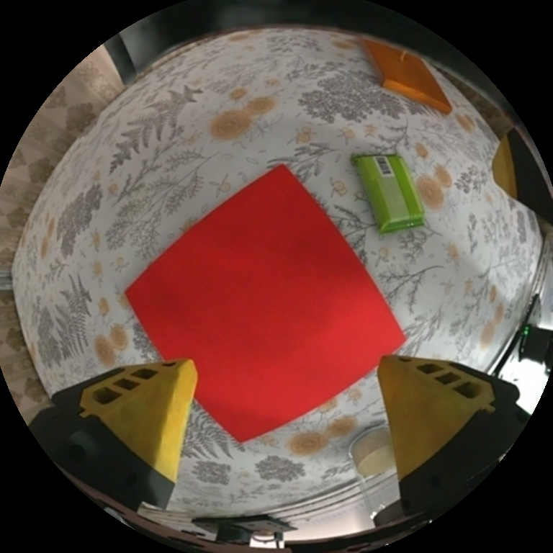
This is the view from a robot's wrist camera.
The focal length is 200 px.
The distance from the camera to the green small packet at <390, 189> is 13.8 centimetres.
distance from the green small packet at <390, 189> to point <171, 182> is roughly 20.1 centimetres
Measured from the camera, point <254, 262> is 15.6 centimetres away.
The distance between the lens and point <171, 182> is 16.2 centimetres.
